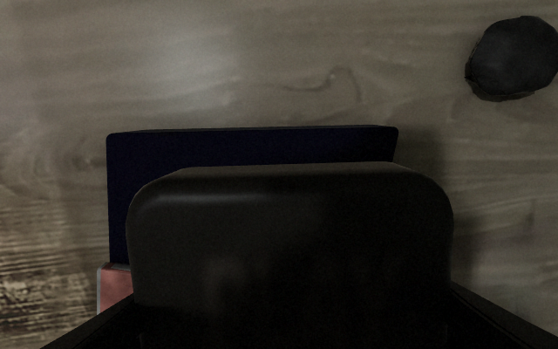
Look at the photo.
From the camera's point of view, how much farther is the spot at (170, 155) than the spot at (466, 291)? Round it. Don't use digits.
nine centimetres
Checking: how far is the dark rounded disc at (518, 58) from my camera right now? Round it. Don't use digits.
eighteen centimetres
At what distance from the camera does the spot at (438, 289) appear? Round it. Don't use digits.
eight centimetres
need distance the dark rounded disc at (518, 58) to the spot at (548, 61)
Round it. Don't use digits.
two centimetres
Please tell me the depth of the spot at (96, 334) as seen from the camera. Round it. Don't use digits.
seven centimetres
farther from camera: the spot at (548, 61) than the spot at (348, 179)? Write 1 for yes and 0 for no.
1
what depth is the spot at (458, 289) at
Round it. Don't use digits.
eight centimetres
